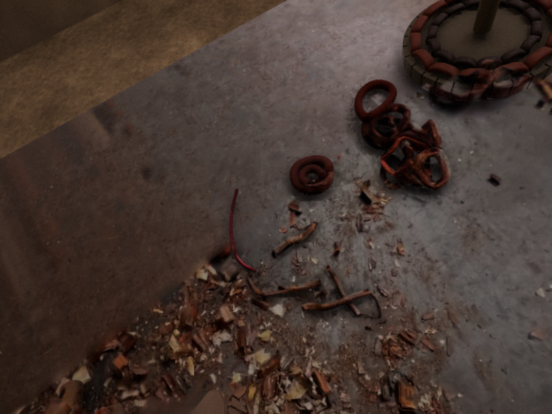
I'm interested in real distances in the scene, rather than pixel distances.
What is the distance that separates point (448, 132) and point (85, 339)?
0.42m

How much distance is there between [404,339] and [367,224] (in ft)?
0.34

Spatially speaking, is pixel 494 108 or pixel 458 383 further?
pixel 494 108

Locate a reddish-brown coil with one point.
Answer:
[325,185]

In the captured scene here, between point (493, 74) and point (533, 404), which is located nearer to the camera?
point (533, 404)

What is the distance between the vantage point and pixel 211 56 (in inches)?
16.74

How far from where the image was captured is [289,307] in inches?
11.10

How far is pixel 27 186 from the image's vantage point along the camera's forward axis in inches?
14.69

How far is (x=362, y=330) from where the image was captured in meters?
0.27

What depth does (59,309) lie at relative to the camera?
1.008ft

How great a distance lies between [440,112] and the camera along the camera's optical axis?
1.133ft

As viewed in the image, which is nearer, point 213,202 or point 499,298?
point 499,298

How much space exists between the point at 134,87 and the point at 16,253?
24.2 cm

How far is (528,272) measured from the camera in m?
0.27

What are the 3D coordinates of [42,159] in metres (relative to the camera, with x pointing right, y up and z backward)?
(-0.289, 0.058, -0.387)

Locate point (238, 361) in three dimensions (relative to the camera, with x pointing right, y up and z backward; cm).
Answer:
(-3.2, -13.3, -26.9)

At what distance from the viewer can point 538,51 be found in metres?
0.29

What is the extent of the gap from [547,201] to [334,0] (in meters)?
0.36
